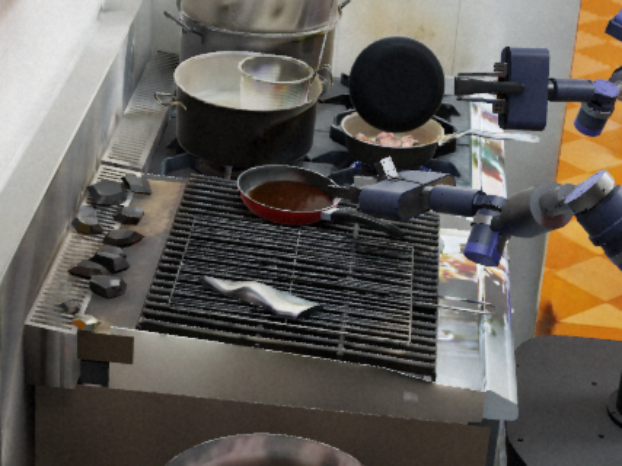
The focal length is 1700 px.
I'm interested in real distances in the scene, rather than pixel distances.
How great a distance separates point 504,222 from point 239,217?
56.2cm

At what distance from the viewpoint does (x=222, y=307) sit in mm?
2656

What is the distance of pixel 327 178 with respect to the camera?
3050 mm

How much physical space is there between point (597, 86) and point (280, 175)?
0.696 m

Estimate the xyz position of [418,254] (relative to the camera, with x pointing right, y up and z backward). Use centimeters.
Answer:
(18.6, -3.6, -292.4)

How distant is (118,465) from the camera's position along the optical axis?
2681mm

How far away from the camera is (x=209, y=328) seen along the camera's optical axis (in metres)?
2.613

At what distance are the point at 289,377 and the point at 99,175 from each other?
0.684 m

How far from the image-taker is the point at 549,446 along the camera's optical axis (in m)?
3.220

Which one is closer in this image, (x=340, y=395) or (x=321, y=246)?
(x=340, y=395)

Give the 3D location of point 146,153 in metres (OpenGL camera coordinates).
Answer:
(-0.309, 0.149, -3.187)

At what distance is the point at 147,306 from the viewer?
8.648 feet

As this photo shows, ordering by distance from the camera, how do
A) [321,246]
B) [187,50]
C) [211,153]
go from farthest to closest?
[187,50]
[211,153]
[321,246]

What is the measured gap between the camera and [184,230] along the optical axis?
9.480ft

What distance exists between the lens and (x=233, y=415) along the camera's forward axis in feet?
8.613

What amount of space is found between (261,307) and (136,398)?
0.242 meters

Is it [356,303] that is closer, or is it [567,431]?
[356,303]
